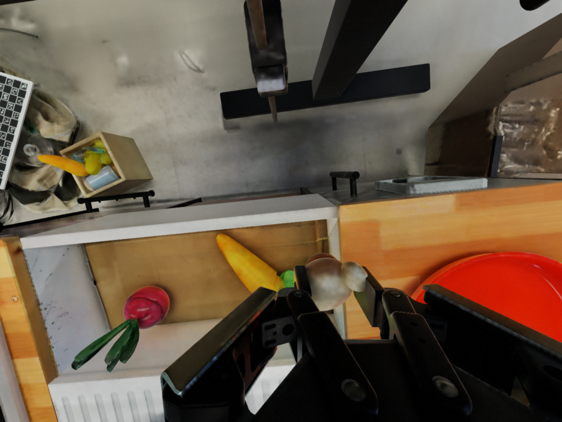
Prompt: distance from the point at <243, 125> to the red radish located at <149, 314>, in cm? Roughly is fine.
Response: The point at <243, 125> and the red radish located at <149, 314> sit about 59 cm from each other.

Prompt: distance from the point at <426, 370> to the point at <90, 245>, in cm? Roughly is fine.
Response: The point at <426, 370> and the point at <90, 245> sit about 39 cm from each other.

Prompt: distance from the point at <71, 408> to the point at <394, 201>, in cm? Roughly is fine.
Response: The point at <71, 408> and the point at <394, 201> sit about 41 cm from each other.

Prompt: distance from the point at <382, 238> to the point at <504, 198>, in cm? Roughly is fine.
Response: The point at <382, 238> and the point at <504, 198> sit about 11 cm from each other.

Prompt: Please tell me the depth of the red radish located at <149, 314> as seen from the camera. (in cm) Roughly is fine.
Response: From where the picture was taken, the red radish located at <149, 314> is about 30 cm away.

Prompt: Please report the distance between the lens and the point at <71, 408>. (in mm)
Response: The distance between the lens and the point at <71, 408> is 264 mm.

